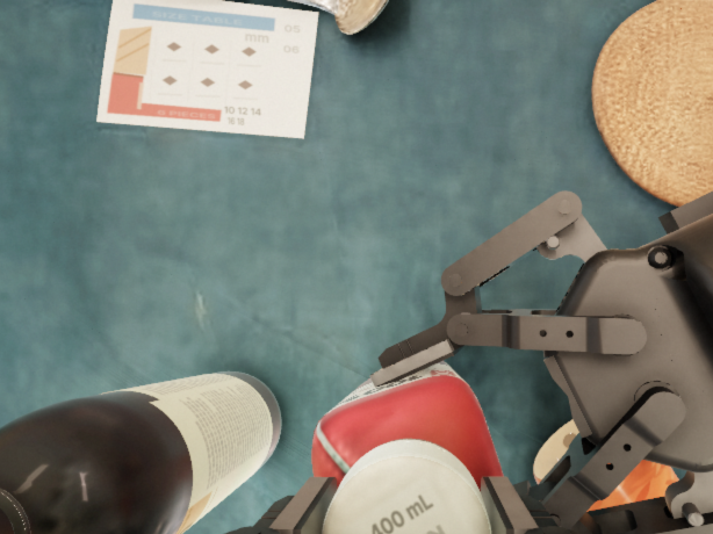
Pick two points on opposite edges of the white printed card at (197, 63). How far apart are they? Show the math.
Real size ≈ 14.4 cm
Opposite edges: (104, 56), (312, 73)
Size in pixels = √((312 − 104)² + (73 − 56)²) = 209 px
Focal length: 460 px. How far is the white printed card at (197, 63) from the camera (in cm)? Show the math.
Depth = focal length × real size / size in pixels = 460 × 14.4 / 209 = 31.7 cm
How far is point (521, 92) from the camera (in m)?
0.318
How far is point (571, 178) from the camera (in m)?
0.311
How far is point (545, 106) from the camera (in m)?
0.317
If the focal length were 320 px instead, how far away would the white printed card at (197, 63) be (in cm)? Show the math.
Depth = focal length × real size / size in pixels = 320 × 14.4 / 209 = 22.0 cm
